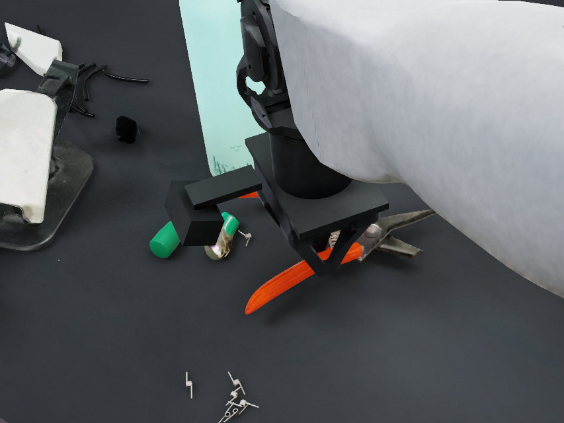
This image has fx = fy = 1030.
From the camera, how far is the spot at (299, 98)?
549 millimetres
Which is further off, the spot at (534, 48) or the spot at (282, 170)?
the spot at (282, 170)
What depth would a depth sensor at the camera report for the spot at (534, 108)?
356 millimetres
